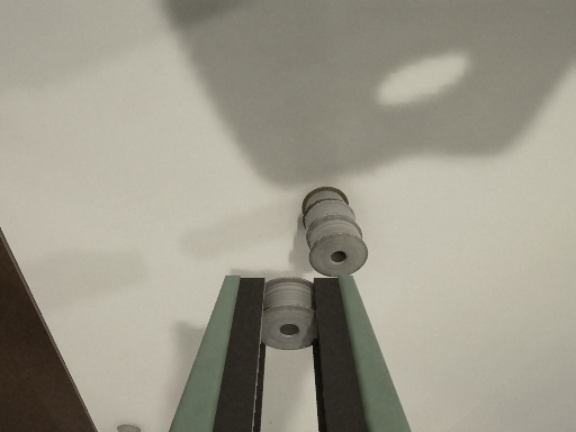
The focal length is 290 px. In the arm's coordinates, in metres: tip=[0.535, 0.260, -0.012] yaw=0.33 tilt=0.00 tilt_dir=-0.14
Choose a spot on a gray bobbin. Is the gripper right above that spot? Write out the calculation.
Gray bobbin: pixel (335, 206)
Where the gripper would land: (288, 207)
Error right in the image ≈ 0.019 m
Error up in the image ≈ 0.012 m
Image right, in the arm's axes = (cos(yaw), sin(yaw)) = (cos(0.33), sin(0.33)) = (0.946, 0.324)
Image up, in the arm's axes = (-sin(yaw), cos(yaw)) = (-0.324, 0.946)
Move = error right × image right + error up × image up = 0.019 × (0.946, 0.324) + 0.012 × (-0.324, 0.946) = (0.014, 0.018) m
Goal = tip + move = (0.535, 0.260) + (0.014, 0.018) = (0.549, 0.278) m
Length of the move = √(0.014² + 0.018²) = 0.023 m
Lined up (within 0.02 m)? 0.023 ≥ 0.02, so no
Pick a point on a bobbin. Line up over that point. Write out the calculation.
Bobbin: pixel (325, 195)
Where the gripper would land: (288, 207)
Error right in the image ≈ 0.015 m
Error up in the image ≈ 0.011 m
Image right, in the arm's axes = (cos(yaw), sin(yaw)) = (cos(0.33), sin(0.33)) = (0.946, 0.324)
Image up, in the arm's axes = (-sin(yaw), cos(yaw)) = (-0.324, 0.946)
Move = error right × image right + error up × image up = 0.015 × (0.946, 0.324) + 0.011 × (-0.324, 0.946) = (0.011, 0.015) m
Goal = tip + move = (0.535, 0.260) + (0.011, 0.015) = (0.546, 0.275) m
Length of the move = √(0.011² + 0.015²) = 0.019 m
Lined up already (within 0.02 m)? 0.019 < 0.02, so yes
